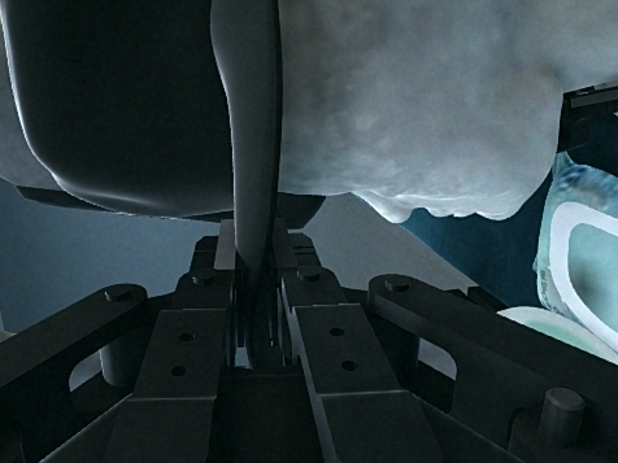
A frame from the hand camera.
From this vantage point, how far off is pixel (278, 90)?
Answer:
About 12.0 cm
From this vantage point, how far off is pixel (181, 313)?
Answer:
About 9.1 cm
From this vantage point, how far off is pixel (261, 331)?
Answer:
About 15.6 cm
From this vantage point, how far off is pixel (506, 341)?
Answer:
About 9.5 cm
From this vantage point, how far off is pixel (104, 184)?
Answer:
About 19.9 cm
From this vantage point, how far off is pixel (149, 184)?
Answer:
About 19.7 cm
